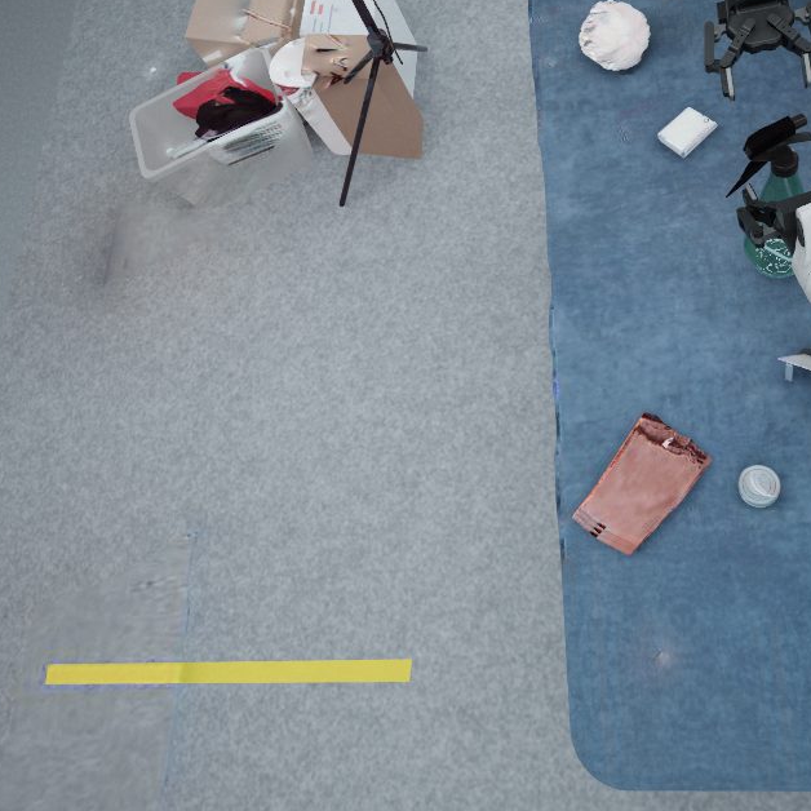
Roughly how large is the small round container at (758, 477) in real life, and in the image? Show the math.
Real size ≈ 5.3 cm
Opposite edges: (737, 486), (780, 486)
Size in the image = 780 − 737 = 43 px
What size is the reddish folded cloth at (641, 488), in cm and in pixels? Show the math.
Real size ≈ 18.2 cm
Opposite edges: (604, 542), (679, 434)
Size in the image = √((679 − 604)² + (542 − 434)²) = 131 px
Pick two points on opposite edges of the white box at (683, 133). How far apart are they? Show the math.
Real size ≈ 7.4 cm
Opposite edges: (669, 147), (703, 115)
Size in the image = √((703 − 669)² + (147 − 115)²) = 47 px
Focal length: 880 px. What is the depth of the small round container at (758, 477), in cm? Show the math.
Distance = focal length × real size / size in the image = 880 × 5.3 / 43 = 108.5 cm
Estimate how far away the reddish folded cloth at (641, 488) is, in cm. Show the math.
Distance = focal length × real size / size in the image = 880 × 18.2 / 131 = 122.3 cm
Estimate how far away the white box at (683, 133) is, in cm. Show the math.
Distance = focal length × real size / size in the image = 880 × 7.4 / 47 = 138.6 cm
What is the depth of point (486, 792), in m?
1.78
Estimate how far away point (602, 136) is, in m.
1.46
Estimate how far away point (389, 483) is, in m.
2.11
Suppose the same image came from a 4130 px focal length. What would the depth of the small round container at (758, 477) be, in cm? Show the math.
Distance = focal length × real size / size in the image = 4130 × 5.3 / 43 = 509.0 cm
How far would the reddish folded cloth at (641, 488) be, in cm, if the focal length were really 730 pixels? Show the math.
Distance = focal length × real size / size in the image = 730 × 18.2 / 131 = 101.4 cm
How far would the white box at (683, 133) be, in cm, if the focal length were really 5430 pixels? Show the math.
Distance = focal length × real size / size in the image = 5430 × 7.4 / 47 = 854.9 cm
